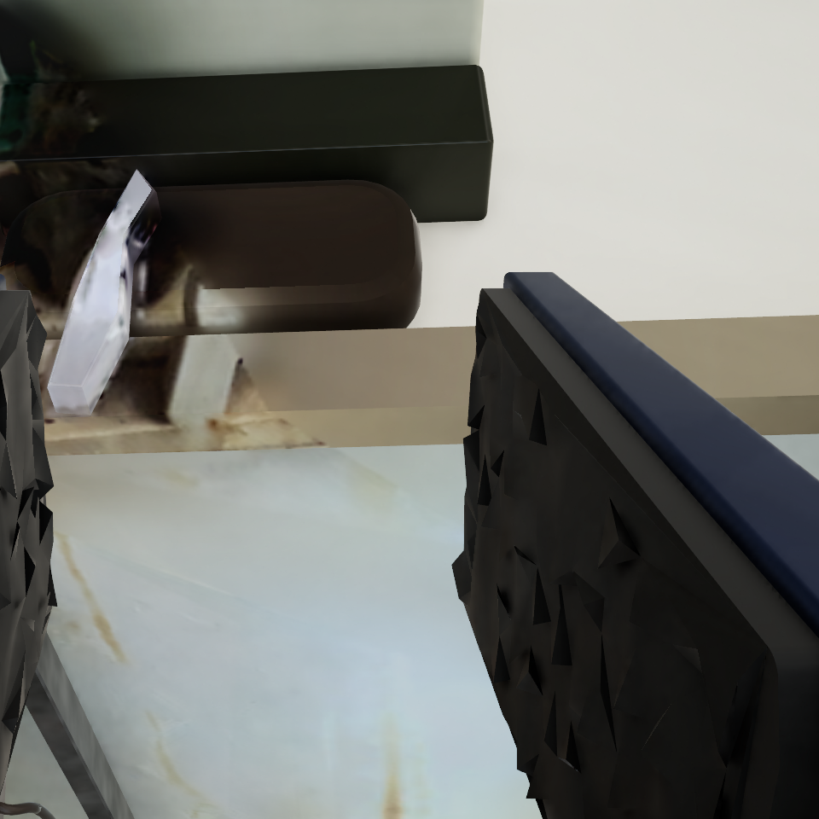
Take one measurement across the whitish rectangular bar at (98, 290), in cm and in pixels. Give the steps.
True span ≈ 2.6 cm
Endpoints: (78, 285), (131, 300)
Span in the image = √((131 − 78)² + (300 − 285)²) = 55 px
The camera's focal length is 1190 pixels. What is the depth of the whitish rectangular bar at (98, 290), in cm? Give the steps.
Distance from the camera = focal length × true span ÷ span in the image = 1190 × 2.6 ÷ 55 = 56.3 cm
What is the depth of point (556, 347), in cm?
7.1
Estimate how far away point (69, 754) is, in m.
0.81
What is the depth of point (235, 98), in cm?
63.8
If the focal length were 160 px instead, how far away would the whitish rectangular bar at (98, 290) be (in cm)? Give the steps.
Distance from the camera = focal length × true span ÷ span in the image = 160 × 2.6 ÷ 55 = 7.6 cm
